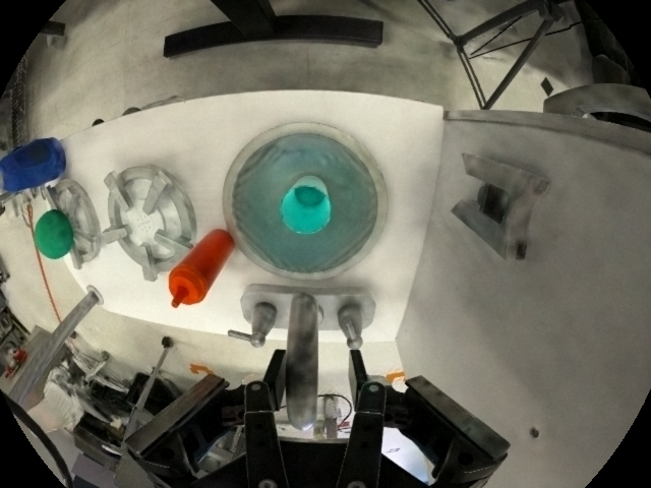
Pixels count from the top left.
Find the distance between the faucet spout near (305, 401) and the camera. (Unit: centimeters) 11.8
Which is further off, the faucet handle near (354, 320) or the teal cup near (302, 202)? teal cup
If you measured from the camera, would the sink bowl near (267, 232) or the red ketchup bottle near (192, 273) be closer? red ketchup bottle
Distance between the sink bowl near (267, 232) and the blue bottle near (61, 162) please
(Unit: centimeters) 31.8
